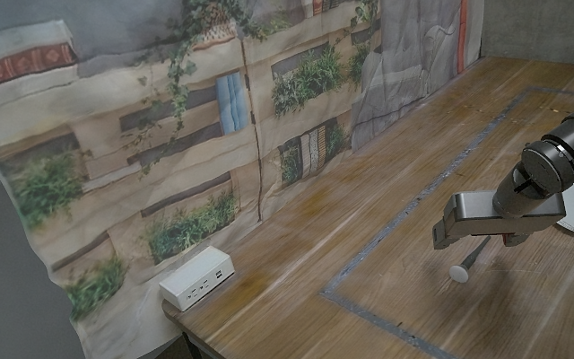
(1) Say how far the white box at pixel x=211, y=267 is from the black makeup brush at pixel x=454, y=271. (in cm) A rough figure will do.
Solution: ~48 centimetres
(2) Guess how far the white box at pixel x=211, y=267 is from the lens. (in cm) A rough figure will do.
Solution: ~103 centimetres
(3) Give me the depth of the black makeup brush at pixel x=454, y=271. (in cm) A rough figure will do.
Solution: ~93 centimetres
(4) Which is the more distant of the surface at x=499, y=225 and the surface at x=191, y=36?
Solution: The surface at x=191, y=36
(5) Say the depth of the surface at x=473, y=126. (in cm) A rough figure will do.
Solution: ~142 centimetres
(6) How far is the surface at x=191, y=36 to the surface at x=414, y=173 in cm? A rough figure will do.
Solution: ~66 centimetres
